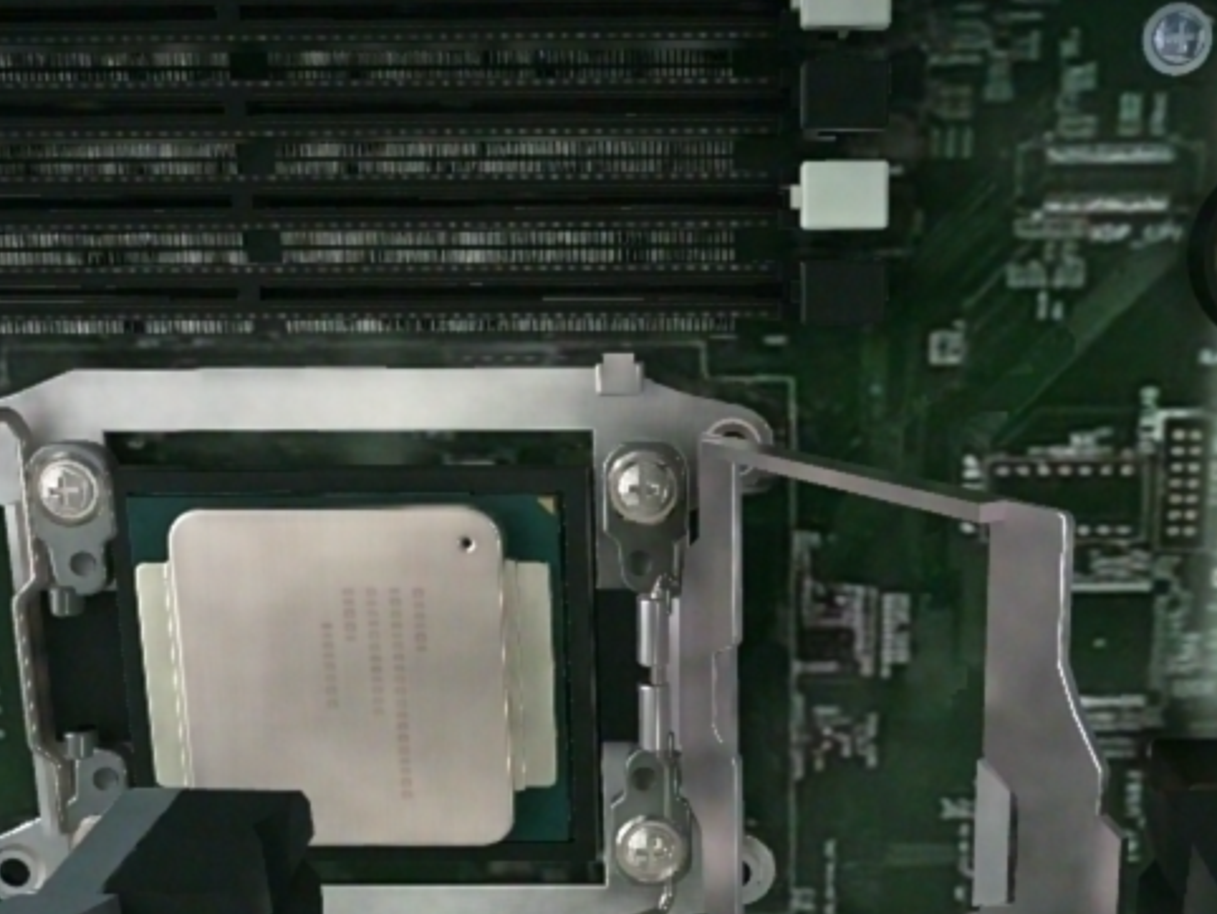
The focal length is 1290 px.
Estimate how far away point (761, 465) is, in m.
0.133
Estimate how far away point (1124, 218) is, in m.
0.154
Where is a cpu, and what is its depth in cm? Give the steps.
Pixel: (334, 632)
Edges: (144, 671), (562, 668)
Apparent size = sqrt((562 - 144)**2 + (671 - 668)**2) = 418 px
True size ~ 5.2 cm
Distance from the camera = focal length * true size / apparent size = 1290 * 5.2 / 418 = 16.0 cm
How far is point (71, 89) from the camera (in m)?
0.146
